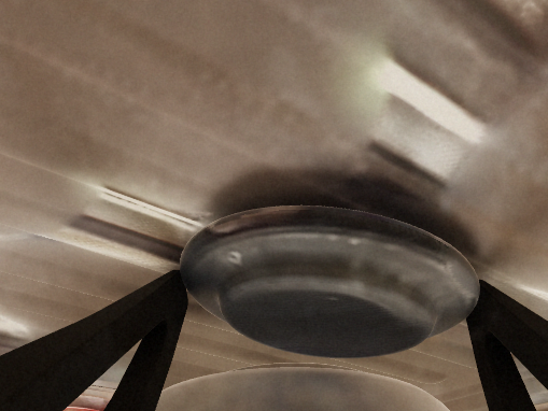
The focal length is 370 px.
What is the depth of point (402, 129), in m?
0.078
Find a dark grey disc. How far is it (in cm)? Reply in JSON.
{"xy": [392, 270], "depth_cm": 9.0}
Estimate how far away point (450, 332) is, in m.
0.152
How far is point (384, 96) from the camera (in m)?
0.072
